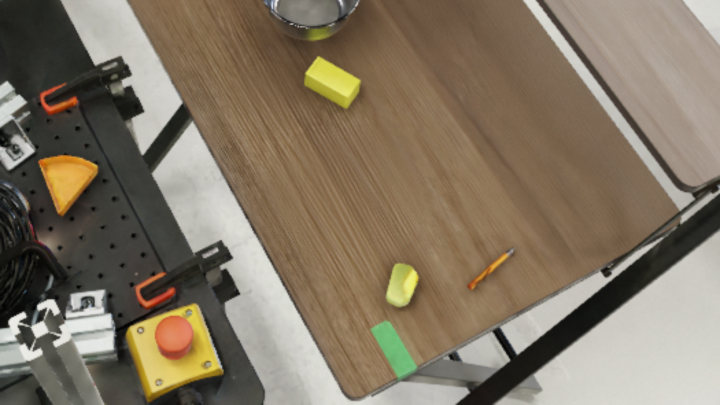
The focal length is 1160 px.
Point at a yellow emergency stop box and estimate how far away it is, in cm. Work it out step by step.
Pixel: (163, 339)
Endpoints: (137, 375), (215, 347)
Size in pixels = √((215 − 137)² + (375 − 347)²) = 83 px
Actual size ≈ 8.4 cm
Depth = focal length × actual size ÷ size in pixels = 1160 × 8.4 ÷ 83 = 117.4 cm
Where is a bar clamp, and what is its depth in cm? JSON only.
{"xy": [222, 291], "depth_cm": 131.9}
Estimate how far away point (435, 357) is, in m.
1.244
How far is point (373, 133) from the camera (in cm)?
137.6
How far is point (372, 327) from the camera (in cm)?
125.7
